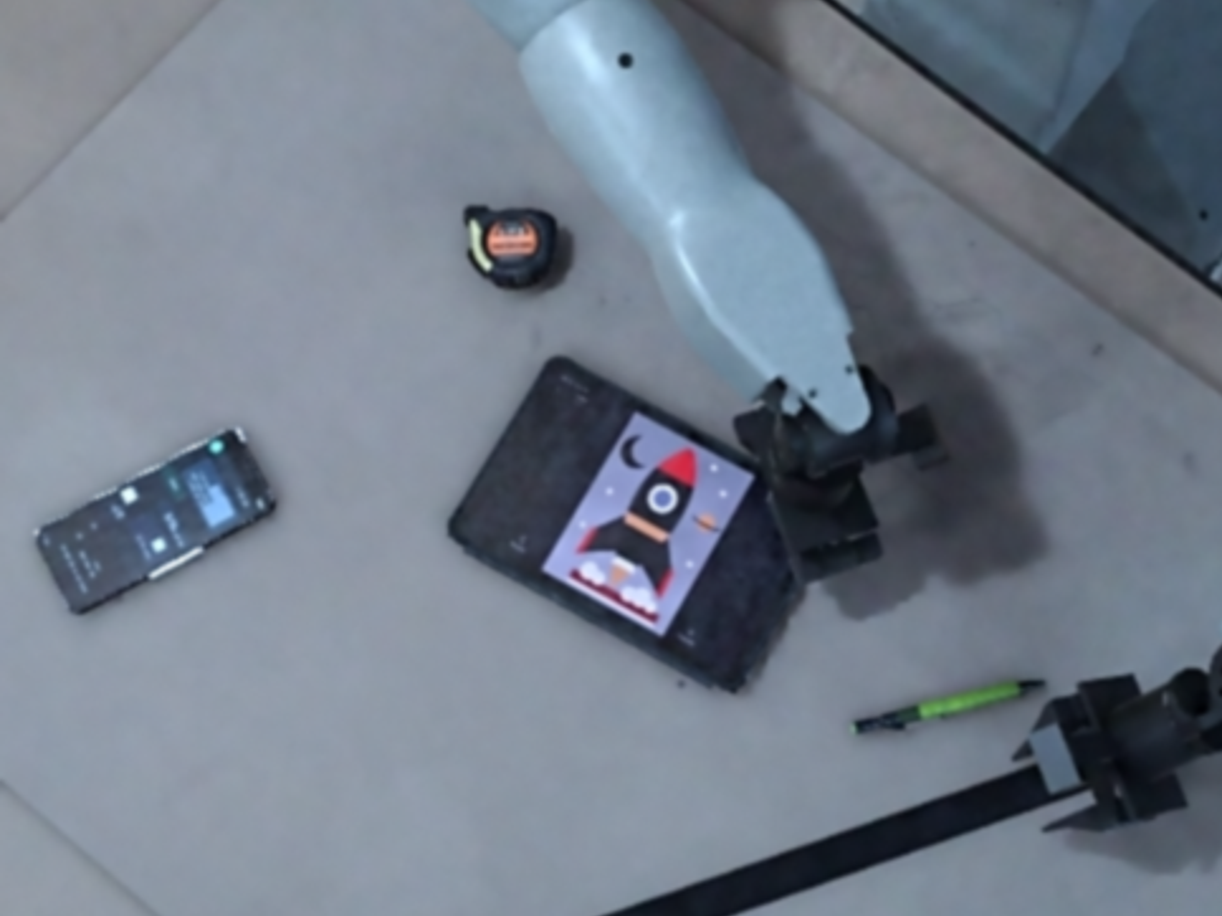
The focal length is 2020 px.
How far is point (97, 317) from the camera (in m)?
1.595
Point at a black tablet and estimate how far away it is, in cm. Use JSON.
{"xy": [646, 487], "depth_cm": 155.0}
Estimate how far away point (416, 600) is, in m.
1.540
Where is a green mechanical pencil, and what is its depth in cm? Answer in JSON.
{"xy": [904, 714], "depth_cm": 150.9}
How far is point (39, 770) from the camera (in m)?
1.506
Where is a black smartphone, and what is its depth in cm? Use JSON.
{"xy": [218, 469], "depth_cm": 155.5}
